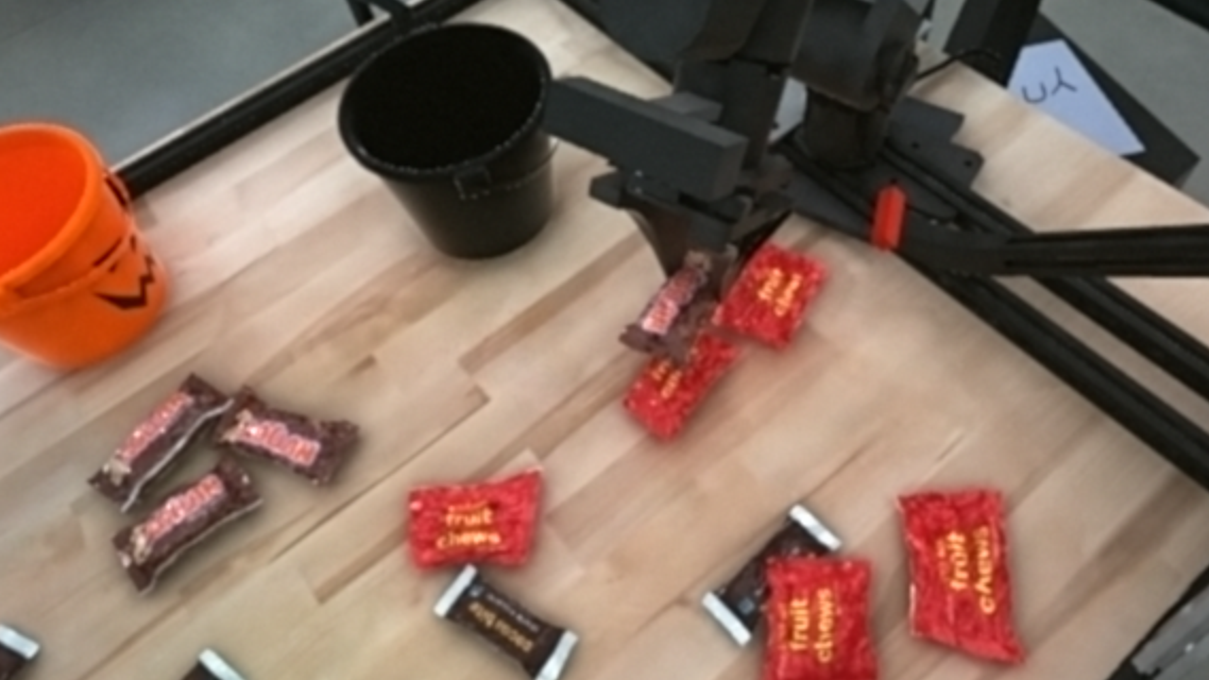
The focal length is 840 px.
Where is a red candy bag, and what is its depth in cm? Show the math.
Location: (974, 562)
Edge pixels: (949, 493), (969, 654)
Span in pixels = sqrt((969 - 949)^2 + (654 - 493)^2) = 162 px
Actual span: about 8.9 cm
Distance from the camera = focal length * actual span / span in pixels = 840 * 8.9 / 162 = 46.1 cm
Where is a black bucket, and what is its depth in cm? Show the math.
Location: (445, 111)
Edge pixels: (392, 42), (550, 219)
Span in pixels = sqrt((550 - 392)^2 + (219 - 42)^2) = 237 px
Actual span: about 16.7 cm
Distance from the camera = focal length * actual span / span in pixels = 840 * 16.7 / 237 = 59.2 cm
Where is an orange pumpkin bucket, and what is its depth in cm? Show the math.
Location: (83, 264)
Edge pixels: (61, 128), (61, 367)
Span in pixels = 367 - 128 = 239 px
Actual span: about 16.8 cm
Distance from the camera = focal length * actual span / span in pixels = 840 * 16.8 / 239 = 59.0 cm
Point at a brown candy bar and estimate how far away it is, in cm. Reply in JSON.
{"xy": [683, 315], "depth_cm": 51.3}
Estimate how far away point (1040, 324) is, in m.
0.541
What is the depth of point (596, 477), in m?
0.534
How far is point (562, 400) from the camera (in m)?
0.566
